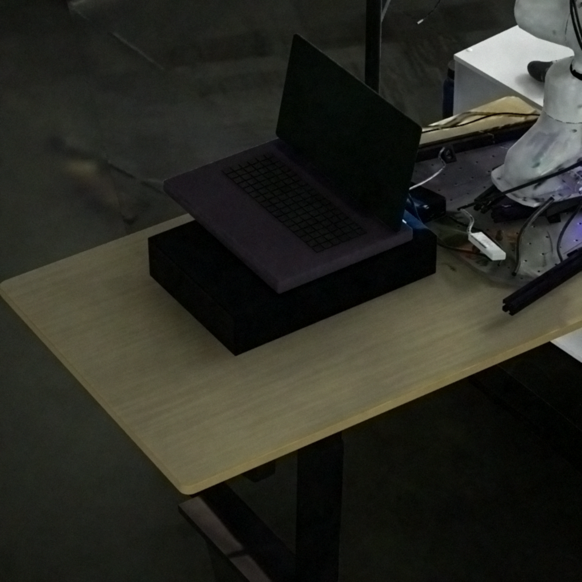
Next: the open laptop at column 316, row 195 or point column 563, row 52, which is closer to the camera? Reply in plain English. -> Going with the open laptop at column 316, row 195.
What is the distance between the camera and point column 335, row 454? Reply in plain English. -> I'd say 4.24 metres.
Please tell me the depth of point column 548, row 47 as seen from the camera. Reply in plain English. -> Looks like 5.18 metres.
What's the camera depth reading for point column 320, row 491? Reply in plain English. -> 4.27 metres, roughly.
